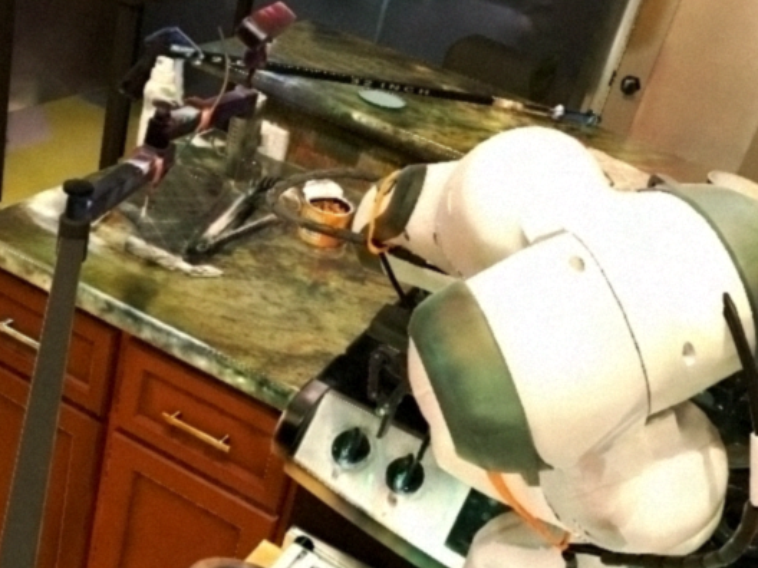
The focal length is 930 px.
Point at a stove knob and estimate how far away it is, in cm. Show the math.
Pixel: (398, 476)
Edge pixels: (387, 484), (423, 466)
Size in pixels = sqrt((423 - 387)^2 + (484 - 466)^2) = 40 px
Real size ≈ 4.8 cm
Depth = focal length * real size / size in pixels = 930 * 4.8 / 40 = 111.6 cm
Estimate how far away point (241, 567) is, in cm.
104.2
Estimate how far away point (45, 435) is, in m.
0.619
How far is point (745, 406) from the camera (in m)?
1.335
